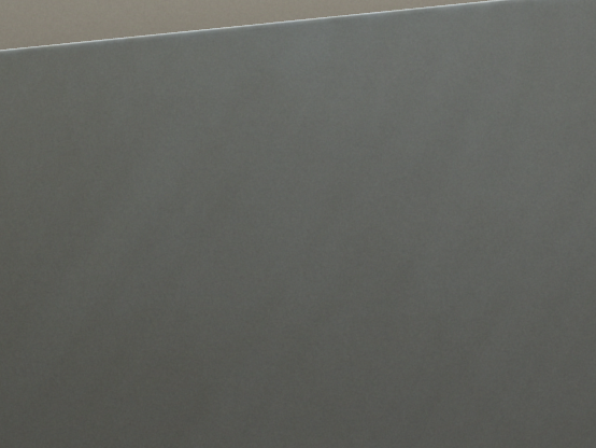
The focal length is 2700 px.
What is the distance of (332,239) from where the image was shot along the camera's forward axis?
17.81 inches

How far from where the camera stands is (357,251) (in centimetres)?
44.8

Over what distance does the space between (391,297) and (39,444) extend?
0.063 m

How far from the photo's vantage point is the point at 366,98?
0.496 m

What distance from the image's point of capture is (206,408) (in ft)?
1.353

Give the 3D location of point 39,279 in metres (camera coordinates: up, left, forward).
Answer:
(-0.009, 0.044, 0.453)

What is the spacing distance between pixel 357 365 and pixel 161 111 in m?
0.100

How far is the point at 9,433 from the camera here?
0.413 metres

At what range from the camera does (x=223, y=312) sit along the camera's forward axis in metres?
0.436

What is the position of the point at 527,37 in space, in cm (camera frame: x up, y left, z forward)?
(3.5, -4.3, 50.9)

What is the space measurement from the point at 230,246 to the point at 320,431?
6.0cm

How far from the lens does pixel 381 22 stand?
0.523m

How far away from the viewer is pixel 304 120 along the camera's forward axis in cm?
49.1

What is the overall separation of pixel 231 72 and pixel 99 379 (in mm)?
105

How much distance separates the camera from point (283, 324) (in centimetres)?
43.1

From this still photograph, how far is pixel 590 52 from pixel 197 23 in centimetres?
10.8

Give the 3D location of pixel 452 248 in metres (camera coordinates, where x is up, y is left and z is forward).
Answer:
(-0.004, -0.025, 0.445)
